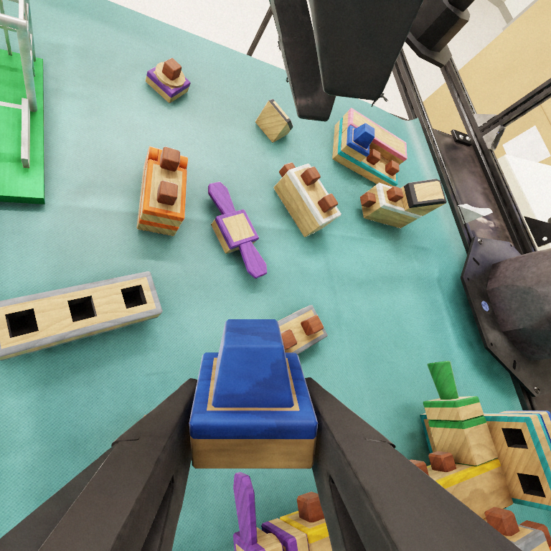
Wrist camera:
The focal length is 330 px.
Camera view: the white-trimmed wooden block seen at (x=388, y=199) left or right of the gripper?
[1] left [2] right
2
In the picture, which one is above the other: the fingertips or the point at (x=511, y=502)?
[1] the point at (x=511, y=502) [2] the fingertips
2
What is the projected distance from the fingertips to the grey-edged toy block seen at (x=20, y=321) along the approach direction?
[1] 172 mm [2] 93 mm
2
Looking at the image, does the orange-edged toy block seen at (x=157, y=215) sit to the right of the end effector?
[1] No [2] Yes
1
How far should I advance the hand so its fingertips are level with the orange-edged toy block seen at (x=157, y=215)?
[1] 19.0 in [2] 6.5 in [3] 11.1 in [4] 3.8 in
2
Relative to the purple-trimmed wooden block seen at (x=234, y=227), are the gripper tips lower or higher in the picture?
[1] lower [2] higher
1
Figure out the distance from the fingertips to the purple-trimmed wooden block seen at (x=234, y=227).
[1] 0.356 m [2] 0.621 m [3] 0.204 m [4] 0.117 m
3
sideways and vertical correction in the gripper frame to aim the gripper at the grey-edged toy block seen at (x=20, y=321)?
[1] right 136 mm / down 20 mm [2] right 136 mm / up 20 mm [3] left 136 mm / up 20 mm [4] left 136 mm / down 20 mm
4
